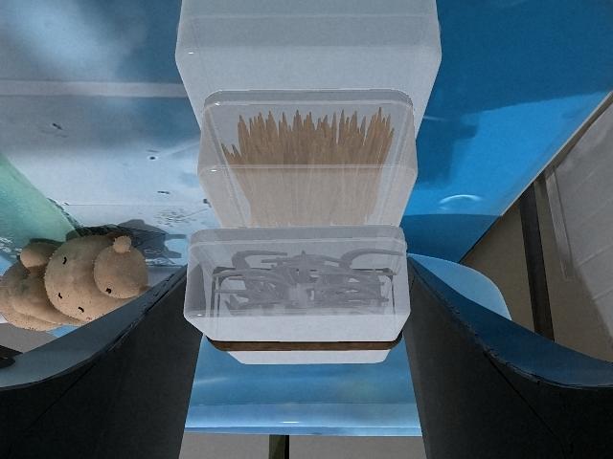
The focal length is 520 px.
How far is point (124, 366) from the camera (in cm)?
9.2
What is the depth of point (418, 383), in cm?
12.8
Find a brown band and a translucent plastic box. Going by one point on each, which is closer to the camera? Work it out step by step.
Brown band: at (315, 345), depth ≈ 15.3 cm
Translucent plastic box: at (230, 263), depth ≈ 12.6 cm
Comparison: 12.6 < 15.3
Answer: translucent plastic box
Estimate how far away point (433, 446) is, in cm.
11.6
